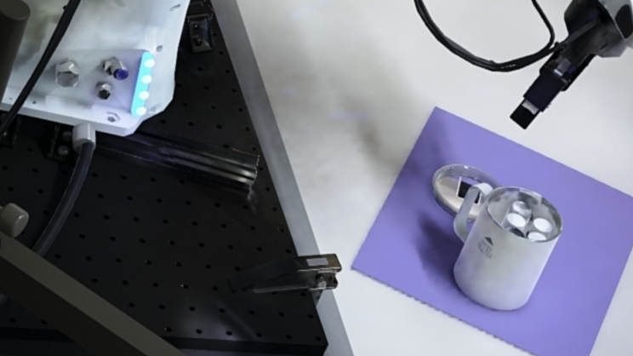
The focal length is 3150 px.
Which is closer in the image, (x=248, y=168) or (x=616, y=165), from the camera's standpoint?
(x=248, y=168)

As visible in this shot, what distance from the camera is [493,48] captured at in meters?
3.619

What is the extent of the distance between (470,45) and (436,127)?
0.180 m

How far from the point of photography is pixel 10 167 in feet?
9.853

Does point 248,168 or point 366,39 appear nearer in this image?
point 248,168

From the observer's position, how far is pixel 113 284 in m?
2.922

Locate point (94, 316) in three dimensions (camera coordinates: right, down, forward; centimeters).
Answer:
(-18.8, 11.7, 265.5)

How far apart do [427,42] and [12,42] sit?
107.9 cm

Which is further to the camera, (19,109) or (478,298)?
(478,298)

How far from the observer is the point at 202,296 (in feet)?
9.674

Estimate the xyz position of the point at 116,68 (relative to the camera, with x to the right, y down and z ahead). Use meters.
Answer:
(-0.191, -0.104, 3.003)

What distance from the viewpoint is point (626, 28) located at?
3111 mm

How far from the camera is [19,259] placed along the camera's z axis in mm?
2680

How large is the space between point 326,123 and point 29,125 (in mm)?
464

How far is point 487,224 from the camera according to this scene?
3.208 meters

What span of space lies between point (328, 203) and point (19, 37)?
78.2cm

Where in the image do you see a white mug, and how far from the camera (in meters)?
[503,268], 3.216 meters

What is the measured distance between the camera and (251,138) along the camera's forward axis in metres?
3.158
